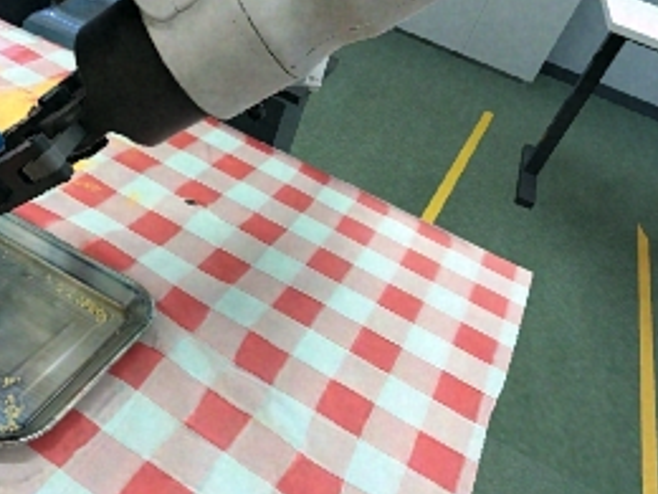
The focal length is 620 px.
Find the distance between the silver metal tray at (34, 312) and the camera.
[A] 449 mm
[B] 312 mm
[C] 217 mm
A
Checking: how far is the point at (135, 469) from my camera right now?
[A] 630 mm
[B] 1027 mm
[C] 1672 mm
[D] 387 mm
D
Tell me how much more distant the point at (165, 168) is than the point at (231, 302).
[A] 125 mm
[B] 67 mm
A
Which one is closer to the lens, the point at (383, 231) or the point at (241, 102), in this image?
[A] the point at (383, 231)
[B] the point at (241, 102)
B
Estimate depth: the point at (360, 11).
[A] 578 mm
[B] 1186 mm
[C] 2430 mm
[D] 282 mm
D
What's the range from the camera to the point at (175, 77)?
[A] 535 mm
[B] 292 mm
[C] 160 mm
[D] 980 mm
B
